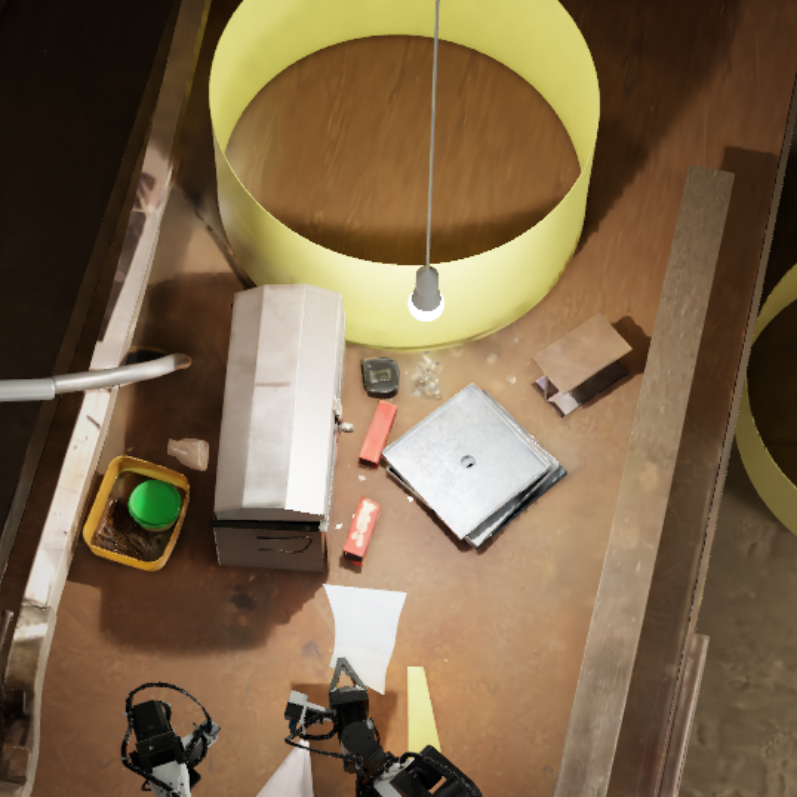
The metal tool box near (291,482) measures 0.7 ft across.
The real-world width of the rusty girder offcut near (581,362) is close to 0.7 ft.
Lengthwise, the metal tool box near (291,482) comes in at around 1.7 ft.
